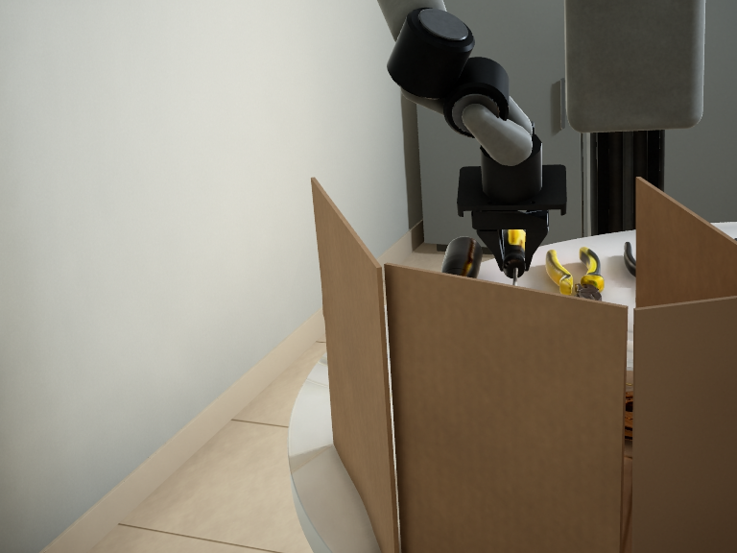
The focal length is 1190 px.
Estimate how far from the lens the surface at 199,421 is. Answer: Around 2.61 m.
Quick one: depth of the surface at 188,319? Answer: Around 2.56 m.
how far away is the yellow handled cutting pliers at 596,283 from the camera in this shot Answer: Around 1.17 m.
Okay, the surface at 603,113 versus the surface at 63,204: which one's closer to the camera? Answer: The surface at 603,113.
Say whether the surface at 83,165 is located less than 5 m from the camera that shot this. Answer yes or no. Answer: Yes.
What's the straight distance from the yellow handled cutting pliers at 596,283 over to the surface at 188,319? Answer: Around 1.52 m.
Work out how far the surface at 168,542 is from the camera's viewpoint. Answer: Around 2.27 m.
If I'm looking through this camera, how far away is the surface at 103,117? Answer: Around 2.23 m.
